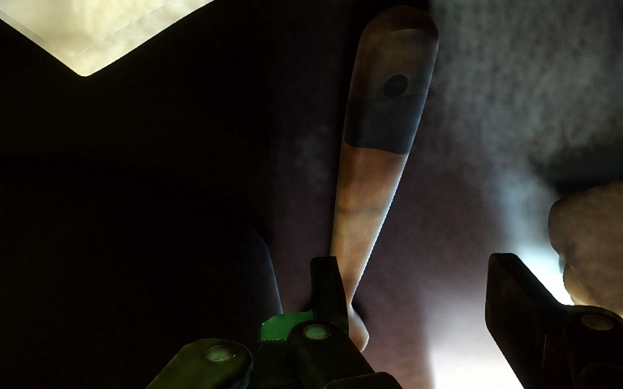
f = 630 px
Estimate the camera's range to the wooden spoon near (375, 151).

Roughly 19.8 cm

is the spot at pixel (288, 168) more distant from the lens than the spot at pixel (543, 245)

No

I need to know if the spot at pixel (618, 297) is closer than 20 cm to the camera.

No

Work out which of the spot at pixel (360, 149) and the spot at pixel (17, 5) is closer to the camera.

The spot at pixel (17, 5)

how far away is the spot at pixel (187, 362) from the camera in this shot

Roughly 11.2 cm

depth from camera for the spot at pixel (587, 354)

Roughly 11.5 cm

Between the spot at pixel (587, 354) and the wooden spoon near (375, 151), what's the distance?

Roughly 9.8 cm

